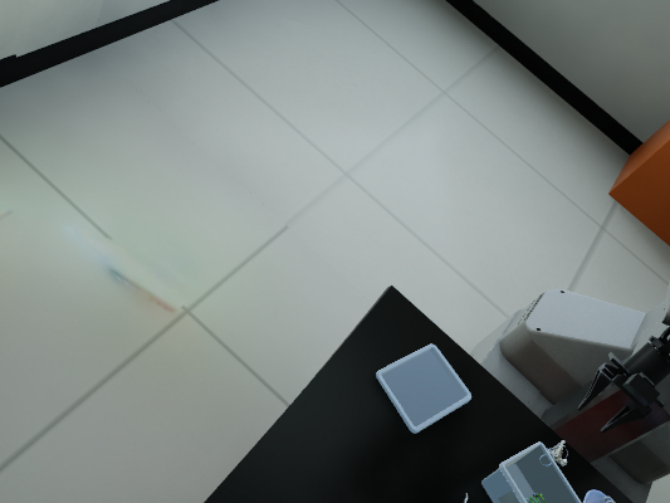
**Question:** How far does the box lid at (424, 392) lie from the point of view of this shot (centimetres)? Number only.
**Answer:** 139

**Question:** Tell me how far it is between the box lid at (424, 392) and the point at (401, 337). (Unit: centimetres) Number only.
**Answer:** 12

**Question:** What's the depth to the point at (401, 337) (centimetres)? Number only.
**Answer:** 145

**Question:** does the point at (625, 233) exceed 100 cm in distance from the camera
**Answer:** Yes

